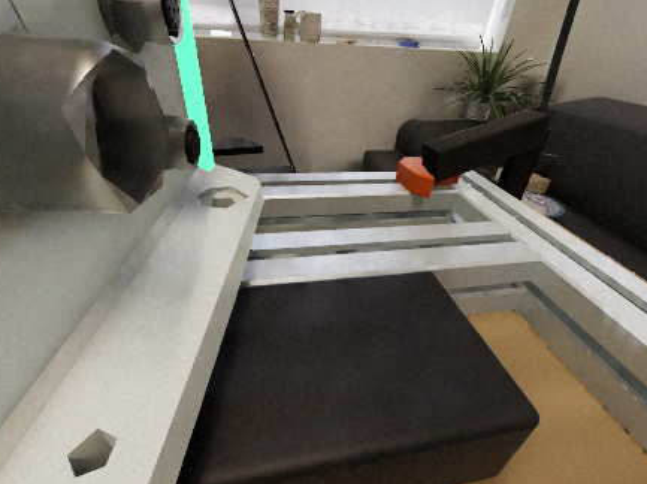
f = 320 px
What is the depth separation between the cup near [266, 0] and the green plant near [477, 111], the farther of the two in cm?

24.2

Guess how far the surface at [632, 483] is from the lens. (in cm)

10.5

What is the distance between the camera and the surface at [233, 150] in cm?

97.4

